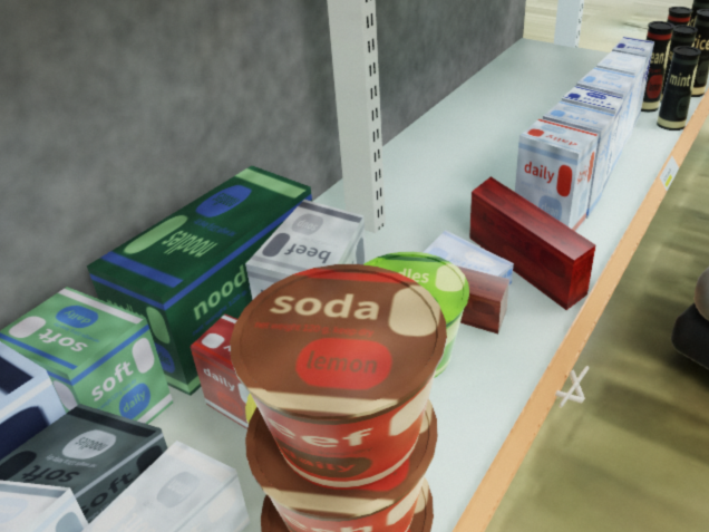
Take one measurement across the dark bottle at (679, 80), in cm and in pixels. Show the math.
Real size ≈ 15.8 cm
Opposite edges: (669, 130), (687, 45)
Size in pixels = sqrt((687 - 669)^2 + (130 - 45)^2) = 87 px
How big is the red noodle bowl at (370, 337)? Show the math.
Real size ≈ 15.4 cm
Opposite edges: (298, 475), (361, 264)
Size in pixels = sqrt((361 - 298)^2 + (475 - 264)^2) = 220 px
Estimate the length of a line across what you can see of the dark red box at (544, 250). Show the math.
Real size ≈ 21.1 cm
Opposite edges: (471, 196), (589, 284)
Size in pixels = sqrt((589 - 471)^2 + (284 - 196)^2) = 147 px
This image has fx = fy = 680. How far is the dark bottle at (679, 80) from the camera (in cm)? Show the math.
Distance = focal length * real size / size in pixels = 680 * 15.8 / 87 = 123.5 cm
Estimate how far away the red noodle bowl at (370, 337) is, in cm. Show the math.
Distance = focal length * real size / size in pixels = 680 * 15.4 / 220 = 47.6 cm
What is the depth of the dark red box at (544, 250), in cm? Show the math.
Distance = focal length * real size / size in pixels = 680 * 21.1 / 147 = 97.6 cm
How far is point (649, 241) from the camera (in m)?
1.282
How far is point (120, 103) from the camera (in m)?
0.768
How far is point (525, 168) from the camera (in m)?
1.015
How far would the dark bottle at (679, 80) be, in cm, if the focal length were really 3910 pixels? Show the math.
Distance = focal length * real size / size in pixels = 3910 * 15.8 / 87 = 710.1 cm
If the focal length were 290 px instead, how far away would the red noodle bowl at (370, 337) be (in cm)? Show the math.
Distance = focal length * real size / size in pixels = 290 * 15.4 / 220 = 20.3 cm
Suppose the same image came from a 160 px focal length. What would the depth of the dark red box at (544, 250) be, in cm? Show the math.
Distance = focal length * real size / size in pixels = 160 * 21.1 / 147 = 23.0 cm
